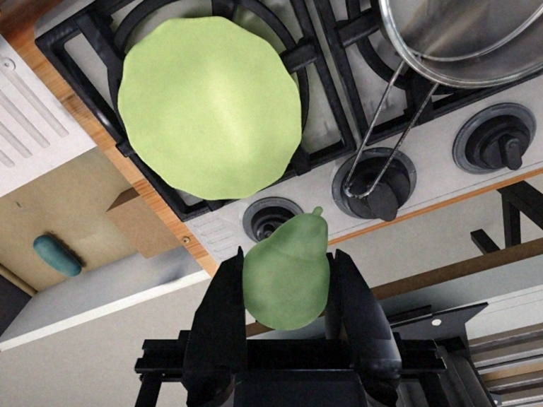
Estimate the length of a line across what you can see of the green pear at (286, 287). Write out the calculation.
True size ≈ 4.2 cm
Opposite edges: (283, 223), (288, 329)
Size in the image = sqrt((288 - 283)^2 + (329 - 223)^2) = 106 px
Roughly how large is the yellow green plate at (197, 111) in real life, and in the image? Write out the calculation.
True size ≈ 9.6 cm
Opposite edges: (118, 111), (300, 105)
Size in the image = sqrt((300 - 118)^2 + (111 - 105)^2) = 182 px
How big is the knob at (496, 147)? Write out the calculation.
True size ≈ 3.3 cm
Opposite edges: (496, 169), (498, 116)
Size in the image = sqrt((498 - 496)^2 + (169 - 116)^2) = 53 px
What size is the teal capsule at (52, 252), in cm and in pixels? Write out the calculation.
True size ≈ 6.8 cm
Opposite edges: (36, 237), (77, 276)
Size in the image = sqrt((77 - 36)^2 + (276 - 237)^2) = 57 px
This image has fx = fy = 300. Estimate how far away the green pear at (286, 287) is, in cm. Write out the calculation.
Distance from the camera = focal length * true size / size in the image = 300 * 4.2 / 106 = 11.9 cm
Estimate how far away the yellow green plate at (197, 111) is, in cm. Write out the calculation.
Distance from the camera = focal length * true size / size in the image = 300 * 9.6 / 182 = 15.8 cm
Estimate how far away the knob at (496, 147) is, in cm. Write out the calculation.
Distance from the camera = focal length * true size / size in the image = 300 * 3.3 / 53 = 18.7 cm
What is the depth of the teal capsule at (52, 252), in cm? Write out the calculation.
Distance from the camera = focal length * true size / size in the image = 300 * 6.8 / 57 = 35.8 cm
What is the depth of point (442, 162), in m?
0.207
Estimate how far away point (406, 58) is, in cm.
12.4
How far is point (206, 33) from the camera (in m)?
0.142
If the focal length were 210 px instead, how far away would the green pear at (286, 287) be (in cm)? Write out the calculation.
Distance from the camera = focal length * true size / size in the image = 210 * 4.2 / 106 = 8.3 cm
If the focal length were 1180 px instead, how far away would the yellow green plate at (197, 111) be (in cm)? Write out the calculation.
Distance from the camera = focal length * true size / size in the image = 1180 * 9.6 / 182 = 62.2 cm
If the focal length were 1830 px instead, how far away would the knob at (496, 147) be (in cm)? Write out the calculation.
Distance from the camera = focal length * true size / size in the image = 1830 * 3.3 / 53 = 113.9 cm
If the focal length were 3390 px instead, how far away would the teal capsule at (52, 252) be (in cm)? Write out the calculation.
Distance from the camera = focal length * true size / size in the image = 3390 * 6.8 / 57 = 404.4 cm
